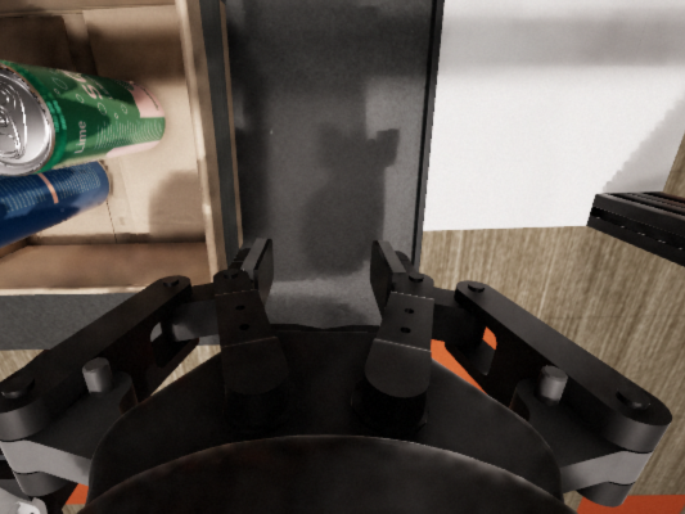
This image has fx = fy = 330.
Measure point 129,99 to point 512,355, straight line. Report lengths in cm. 25.9 centimetres
Distance from point 528,103 to point 276,10? Report lengths in cm. 21.7 centimetres
Of the two, point 590,132 and point 129,99, which one is farther back? point 590,132
What's the depth to point 528,103? Report lengths in cm. 29.4 centimetres
Which is farther from the spot the photo was taken from, point 422,167 or point 512,355? point 422,167
For this image, determine the depth of point 401,94. Report lengths in cm. 27.8 centimetres
What's the straight distance from point 422,167 over to point 401,94? Report lengths in cm. 6.2 centimetres
